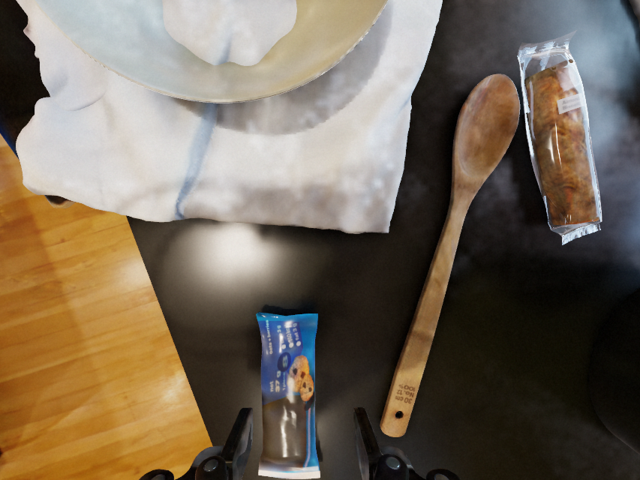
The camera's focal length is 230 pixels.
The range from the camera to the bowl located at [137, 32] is 12 centimeters.
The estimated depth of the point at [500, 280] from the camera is 21 centimeters.
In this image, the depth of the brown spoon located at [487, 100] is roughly 19 centimeters.
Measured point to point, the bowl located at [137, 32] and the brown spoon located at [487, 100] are 24 centimeters apart.
